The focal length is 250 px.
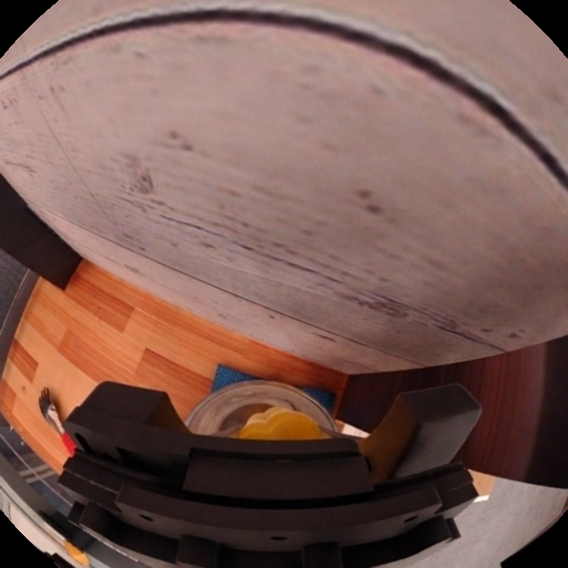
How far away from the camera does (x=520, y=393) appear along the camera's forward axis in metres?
0.050

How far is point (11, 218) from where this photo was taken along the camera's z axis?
116 millimetres

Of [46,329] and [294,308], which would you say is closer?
[294,308]

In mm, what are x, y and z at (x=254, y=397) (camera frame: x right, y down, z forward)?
(-26, 97, 199)

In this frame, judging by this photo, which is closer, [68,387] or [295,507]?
[295,507]

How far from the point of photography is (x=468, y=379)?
79 millimetres

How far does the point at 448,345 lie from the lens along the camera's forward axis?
0.078 m

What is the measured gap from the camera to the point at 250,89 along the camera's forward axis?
0.026m

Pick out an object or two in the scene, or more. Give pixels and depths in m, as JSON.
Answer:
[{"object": "fork", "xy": [51, 411], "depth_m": 0.156}]

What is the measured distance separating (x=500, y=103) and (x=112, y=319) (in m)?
0.288

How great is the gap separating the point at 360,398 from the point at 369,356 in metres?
0.069

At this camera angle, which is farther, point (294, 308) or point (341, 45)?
point (294, 308)

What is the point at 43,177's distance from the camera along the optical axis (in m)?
0.071

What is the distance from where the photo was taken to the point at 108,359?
0.199 meters

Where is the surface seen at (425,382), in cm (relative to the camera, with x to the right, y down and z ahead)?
(7.4, 5.1, 10.9)

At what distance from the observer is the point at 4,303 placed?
194 mm

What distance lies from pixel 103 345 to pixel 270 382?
0.179 metres

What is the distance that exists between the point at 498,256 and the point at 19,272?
460mm
